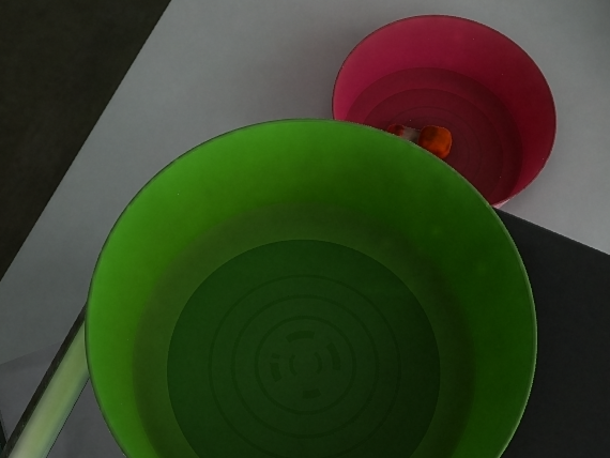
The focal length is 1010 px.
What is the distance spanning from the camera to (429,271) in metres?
0.321

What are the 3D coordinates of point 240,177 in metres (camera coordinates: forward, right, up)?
(0.304, -0.019, 0.016)

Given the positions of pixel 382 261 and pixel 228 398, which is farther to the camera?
pixel 382 261

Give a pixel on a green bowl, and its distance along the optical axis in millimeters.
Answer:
(442, 403), 307 millimeters

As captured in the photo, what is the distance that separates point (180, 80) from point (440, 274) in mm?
308

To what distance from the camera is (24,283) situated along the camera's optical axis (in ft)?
1.748

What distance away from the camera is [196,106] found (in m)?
0.580

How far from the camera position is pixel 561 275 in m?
0.327

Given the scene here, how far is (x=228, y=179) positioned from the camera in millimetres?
302

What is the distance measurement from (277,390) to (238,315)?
27 mm

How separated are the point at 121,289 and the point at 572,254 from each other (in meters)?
0.147

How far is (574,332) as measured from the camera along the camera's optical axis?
1.049 ft

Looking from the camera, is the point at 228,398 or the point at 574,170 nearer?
the point at 228,398

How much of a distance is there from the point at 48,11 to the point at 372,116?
102.3cm

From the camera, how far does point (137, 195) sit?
276mm

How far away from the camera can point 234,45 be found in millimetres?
598

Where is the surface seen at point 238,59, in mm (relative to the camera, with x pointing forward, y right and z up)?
(594, -39, 99)
